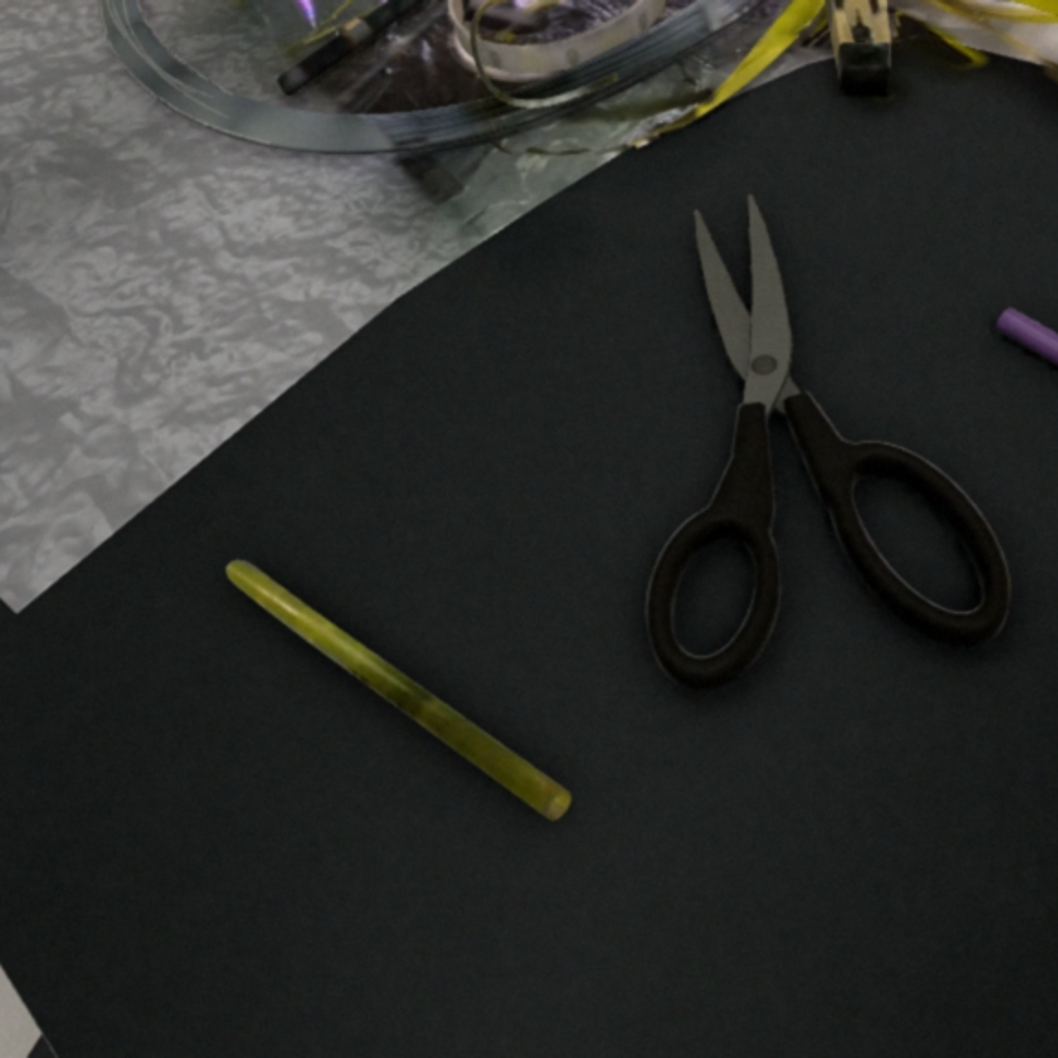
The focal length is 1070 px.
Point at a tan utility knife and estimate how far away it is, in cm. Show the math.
Pixel: (871, 61)
Edges: (832, 46), (890, 42)
Size in the image = √((890 - 832)² + (46 - 42)²) = 58 px
Actual size ≈ 2.0 cm
Distance from the camera = focal length · actual size / size in the image = 1070 · 2.0 / 58 = 36.9 cm
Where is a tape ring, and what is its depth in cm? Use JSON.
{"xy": [555, 50], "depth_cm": 39.0}
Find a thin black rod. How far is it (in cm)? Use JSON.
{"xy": [326, 59], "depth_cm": 41.9}
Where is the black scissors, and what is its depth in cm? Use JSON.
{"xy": [739, 495], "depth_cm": 27.3}
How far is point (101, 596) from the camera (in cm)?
30.3
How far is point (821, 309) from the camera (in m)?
0.316
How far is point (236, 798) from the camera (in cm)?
26.3
